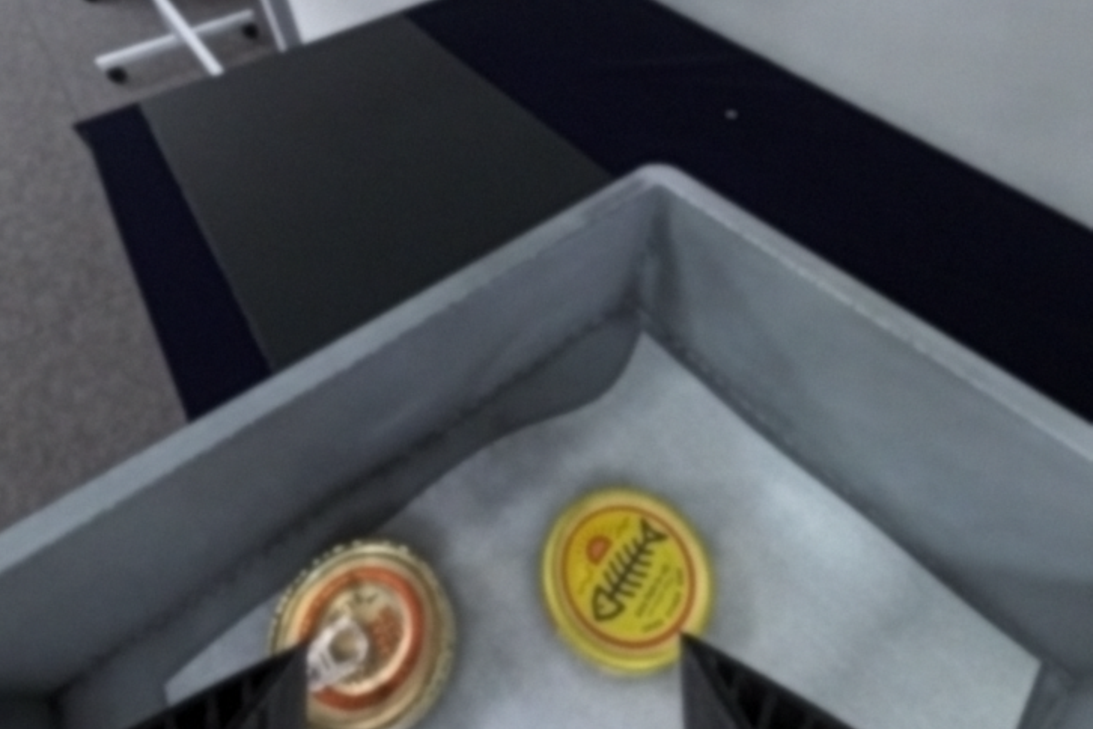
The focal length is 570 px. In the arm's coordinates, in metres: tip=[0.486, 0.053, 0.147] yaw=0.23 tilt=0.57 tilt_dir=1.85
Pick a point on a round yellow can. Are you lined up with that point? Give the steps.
Round yellow can: pixel (640, 585)
Spot straight below the gripper: (512, 691)
Offset right in the picture ≈ 0.057 m
Offset up in the picture ≈ 0.036 m
Picture right, in the arm's axes = (cos(yaw), sin(yaw)) = (cos(0.23), sin(0.23)) = (0.974, 0.228)
Picture up, in the arm's axes = (-sin(yaw), cos(yaw)) = (-0.228, 0.974)
Move = offset right × picture right + offset up × picture up = 0.057 × (0.974, 0.228) + 0.036 × (-0.228, 0.974) = (0.047, 0.048) m
New position = tip + move = (0.486, 0.053) + (0.047, 0.048) = (0.533, 0.101) m
Distance to move = √(0.047² + 0.048²) = 0.067 m
Lined up (within 0.02 m)? 0.067 ≥ 0.02, so no
